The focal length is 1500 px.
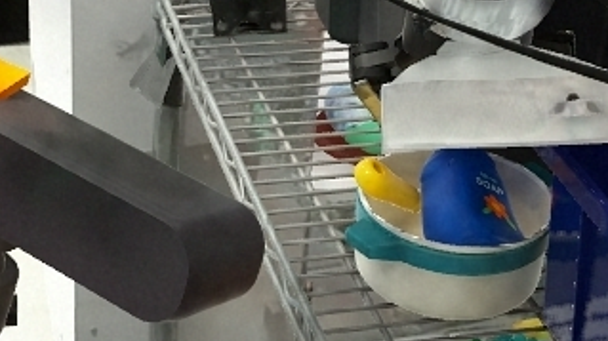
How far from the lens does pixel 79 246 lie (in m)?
0.39

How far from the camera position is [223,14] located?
1266 millimetres

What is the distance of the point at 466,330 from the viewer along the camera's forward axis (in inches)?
66.36

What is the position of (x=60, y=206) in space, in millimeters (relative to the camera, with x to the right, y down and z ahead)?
(-64, 9, 392)

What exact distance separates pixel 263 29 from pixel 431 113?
0.49 m

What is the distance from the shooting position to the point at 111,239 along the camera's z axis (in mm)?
384

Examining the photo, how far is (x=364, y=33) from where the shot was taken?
1240 millimetres

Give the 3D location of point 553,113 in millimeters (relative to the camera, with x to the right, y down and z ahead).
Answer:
(132, -30, 810)

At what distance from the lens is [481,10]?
79.9 cm

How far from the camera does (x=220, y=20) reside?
4.162 feet

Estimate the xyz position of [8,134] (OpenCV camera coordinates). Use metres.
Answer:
(-0.080, -0.010, 0.401)

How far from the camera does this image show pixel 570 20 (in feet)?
3.29

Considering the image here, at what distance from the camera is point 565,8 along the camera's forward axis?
1.00 m
